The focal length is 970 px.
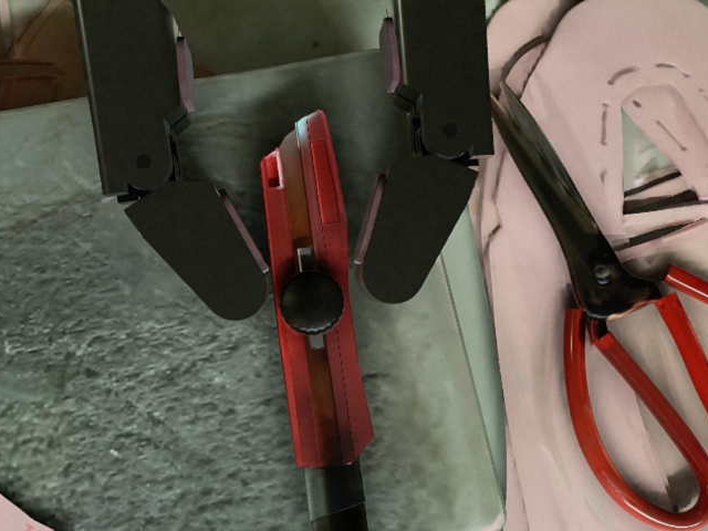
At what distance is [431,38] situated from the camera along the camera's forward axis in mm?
321

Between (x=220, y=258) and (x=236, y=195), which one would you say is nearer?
(x=220, y=258)

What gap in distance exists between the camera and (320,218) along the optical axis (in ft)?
1.144

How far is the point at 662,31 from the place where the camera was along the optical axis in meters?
0.441

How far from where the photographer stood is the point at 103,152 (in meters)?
0.313

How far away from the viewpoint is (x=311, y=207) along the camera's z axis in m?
0.349

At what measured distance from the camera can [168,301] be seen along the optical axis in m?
0.356

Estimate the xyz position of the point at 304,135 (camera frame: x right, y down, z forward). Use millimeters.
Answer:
(-18, -48, 355)

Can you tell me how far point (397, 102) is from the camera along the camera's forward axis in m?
0.349

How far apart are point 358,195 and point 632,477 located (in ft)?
0.526

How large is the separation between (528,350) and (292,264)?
11.6 centimetres

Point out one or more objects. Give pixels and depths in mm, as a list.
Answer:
- red-handled scissors (571, 228): 409 mm
- red utility knife (303, 233): 350 mm

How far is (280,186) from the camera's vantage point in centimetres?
35.1

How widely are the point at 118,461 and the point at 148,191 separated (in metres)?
0.098

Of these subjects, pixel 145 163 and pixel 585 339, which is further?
pixel 585 339

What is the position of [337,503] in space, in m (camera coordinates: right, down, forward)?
(-0.005, 0.081, 0.330)

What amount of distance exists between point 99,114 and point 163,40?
0.032m

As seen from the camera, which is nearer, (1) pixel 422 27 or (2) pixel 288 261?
(1) pixel 422 27
